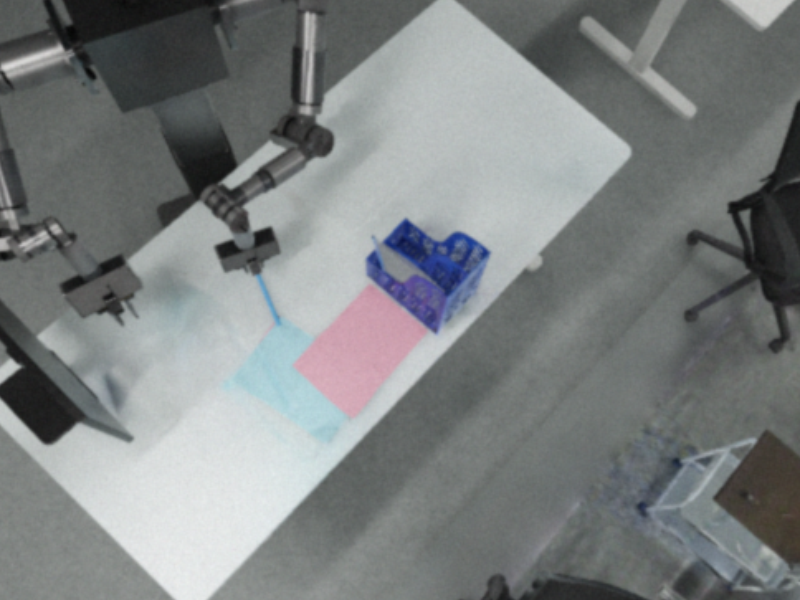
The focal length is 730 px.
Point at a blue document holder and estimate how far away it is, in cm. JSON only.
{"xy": [453, 296], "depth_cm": 180.5}
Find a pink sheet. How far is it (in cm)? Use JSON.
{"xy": [356, 347], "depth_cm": 199.5}
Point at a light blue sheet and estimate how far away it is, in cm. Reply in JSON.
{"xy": [278, 357], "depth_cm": 196.3}
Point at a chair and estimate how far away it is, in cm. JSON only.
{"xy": [799, 228], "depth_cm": 253.5}
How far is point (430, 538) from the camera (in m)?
2.613
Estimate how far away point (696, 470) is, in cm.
273.8
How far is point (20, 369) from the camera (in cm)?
186.7
